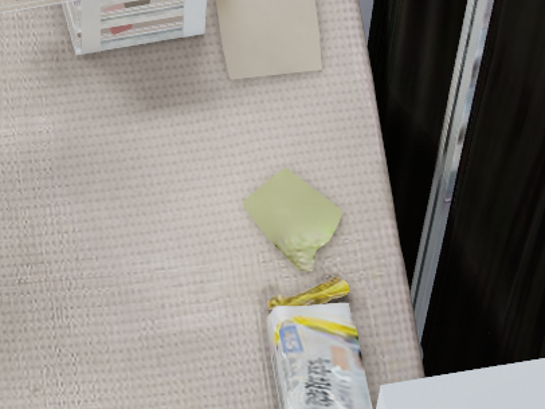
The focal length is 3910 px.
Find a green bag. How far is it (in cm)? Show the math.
Pixel: (298, 205)
Edge pixels: (263, 183), (323, 243)
Span in pixels = √((323 - 263)² + (243 - 183)²) = 85 px
Real span ≈ 9.9 cm
Distance from the camera = focal length × real span / span in pixels = 3910 × 9.9 / 85 = 455.4 cm
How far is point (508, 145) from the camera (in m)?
4.189
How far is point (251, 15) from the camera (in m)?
4.491
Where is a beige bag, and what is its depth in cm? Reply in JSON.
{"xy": [257, 35], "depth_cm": 448.4}
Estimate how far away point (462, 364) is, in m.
4.778
